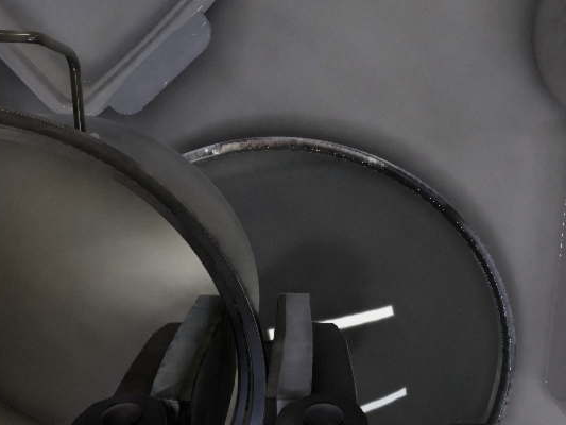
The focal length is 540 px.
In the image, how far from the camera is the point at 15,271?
13.8 centimetres

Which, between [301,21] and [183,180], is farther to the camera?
[301,21]

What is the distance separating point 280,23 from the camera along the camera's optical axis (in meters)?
0.25

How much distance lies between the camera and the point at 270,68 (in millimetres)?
253

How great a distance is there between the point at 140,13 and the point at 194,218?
0.19 meters

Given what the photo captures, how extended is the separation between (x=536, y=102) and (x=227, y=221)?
0.19 meters

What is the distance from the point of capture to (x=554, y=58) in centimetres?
21.9

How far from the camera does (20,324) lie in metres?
0.14

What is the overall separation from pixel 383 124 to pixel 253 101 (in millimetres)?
63

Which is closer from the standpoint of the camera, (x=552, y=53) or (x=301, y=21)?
(x=552, y=53)

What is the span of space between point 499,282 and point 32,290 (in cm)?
21.1

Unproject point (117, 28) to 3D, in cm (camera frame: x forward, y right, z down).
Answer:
(25.0, -7.5, -8.3)

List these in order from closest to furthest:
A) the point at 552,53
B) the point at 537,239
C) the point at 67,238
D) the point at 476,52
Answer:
the point at 67,238
the point at 552,53
the point at 476,52
the point at 537,239

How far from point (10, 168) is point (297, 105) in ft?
0.49

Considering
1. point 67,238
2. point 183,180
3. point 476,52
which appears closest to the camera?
point 183,180

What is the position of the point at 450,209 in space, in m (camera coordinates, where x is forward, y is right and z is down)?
(0.253, 0.080, -0.001)

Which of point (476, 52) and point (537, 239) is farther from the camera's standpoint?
point (537, 239)

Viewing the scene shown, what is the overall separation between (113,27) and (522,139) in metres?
0.20

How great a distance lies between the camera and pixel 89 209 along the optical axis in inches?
5.21

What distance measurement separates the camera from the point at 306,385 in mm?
78

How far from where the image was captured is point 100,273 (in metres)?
0.14

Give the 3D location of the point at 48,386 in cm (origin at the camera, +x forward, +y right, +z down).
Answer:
(14.8, -6.4, 4.7)

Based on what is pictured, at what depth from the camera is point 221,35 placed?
0.823ft
